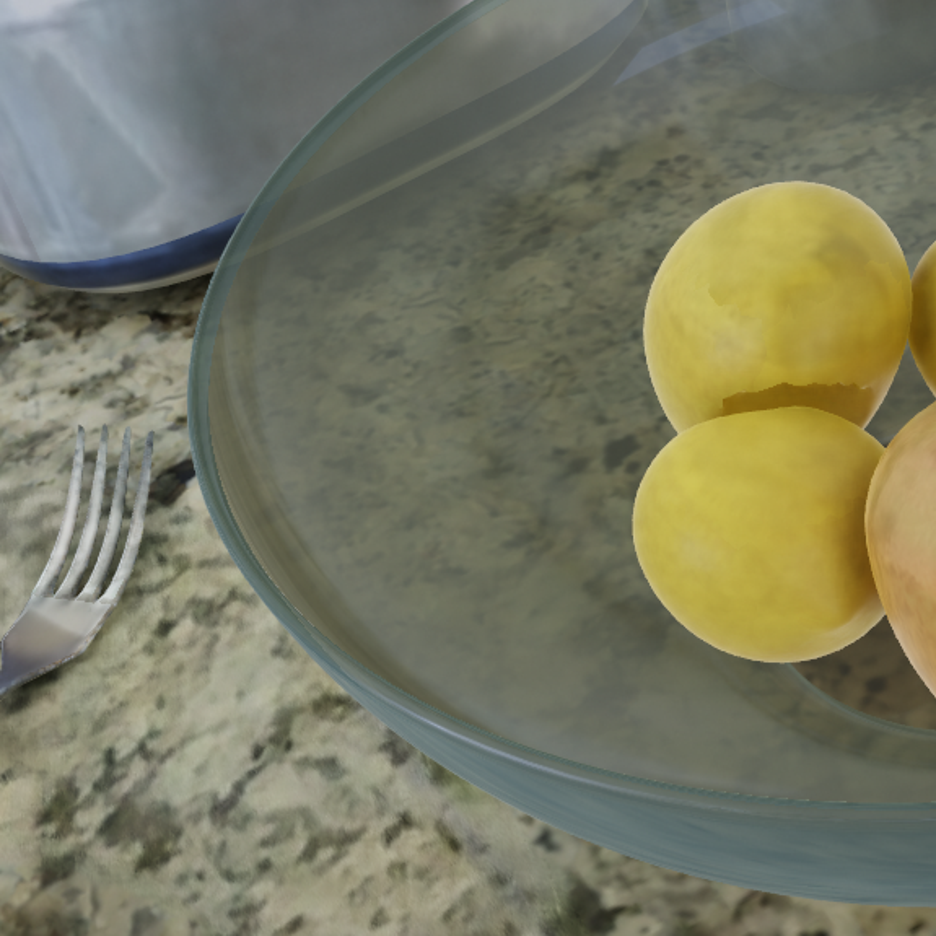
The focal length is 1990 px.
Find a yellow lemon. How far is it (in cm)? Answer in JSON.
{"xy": [796, 254], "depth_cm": 40.9}
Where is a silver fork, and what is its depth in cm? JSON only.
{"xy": [54, 632], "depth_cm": 49.7}
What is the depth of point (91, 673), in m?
0.485
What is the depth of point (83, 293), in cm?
61.6
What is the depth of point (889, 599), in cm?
36.8
